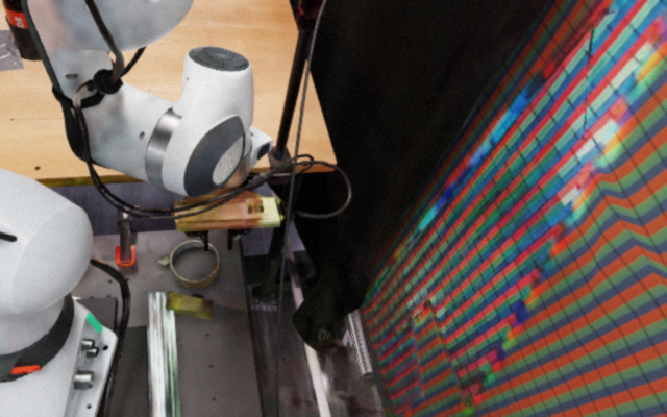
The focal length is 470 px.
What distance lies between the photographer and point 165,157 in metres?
0.489

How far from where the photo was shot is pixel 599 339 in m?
0.714

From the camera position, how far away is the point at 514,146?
86.3cm

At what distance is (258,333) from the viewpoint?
164.0 centimetres

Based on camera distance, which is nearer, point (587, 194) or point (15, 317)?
point (15, 317)

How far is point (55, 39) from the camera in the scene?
0.367 m

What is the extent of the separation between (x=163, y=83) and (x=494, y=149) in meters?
0.704

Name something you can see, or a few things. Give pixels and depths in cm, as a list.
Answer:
- short round cylinder (190,285): 79.5 cm

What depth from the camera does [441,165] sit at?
42.94 inches

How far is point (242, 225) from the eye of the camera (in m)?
0.616

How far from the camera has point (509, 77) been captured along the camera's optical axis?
86.5 centimetres

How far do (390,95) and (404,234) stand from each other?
1.312 ft

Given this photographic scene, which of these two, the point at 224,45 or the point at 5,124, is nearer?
the point at 5,124

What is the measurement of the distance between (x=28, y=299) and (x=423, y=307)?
0.989 metres

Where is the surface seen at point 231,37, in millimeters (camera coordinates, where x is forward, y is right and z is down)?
(1151, -247, -417)

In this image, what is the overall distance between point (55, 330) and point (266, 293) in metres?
1.103

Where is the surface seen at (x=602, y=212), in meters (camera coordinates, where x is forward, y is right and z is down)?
(0.696, 0.396, 0.005)
